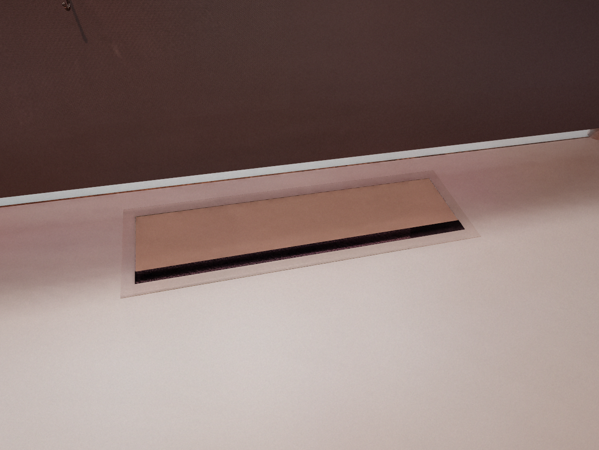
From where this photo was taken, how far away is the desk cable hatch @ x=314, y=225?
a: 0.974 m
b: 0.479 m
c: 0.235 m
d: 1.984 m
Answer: b
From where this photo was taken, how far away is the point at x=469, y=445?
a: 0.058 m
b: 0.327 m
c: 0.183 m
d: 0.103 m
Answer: b
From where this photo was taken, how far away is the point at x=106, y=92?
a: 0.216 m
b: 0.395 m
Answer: b
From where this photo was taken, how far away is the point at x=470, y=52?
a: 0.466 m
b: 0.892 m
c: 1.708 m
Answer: a
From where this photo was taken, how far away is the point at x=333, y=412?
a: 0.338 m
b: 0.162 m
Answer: a
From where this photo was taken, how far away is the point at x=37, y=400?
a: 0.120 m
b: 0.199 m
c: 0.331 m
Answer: c
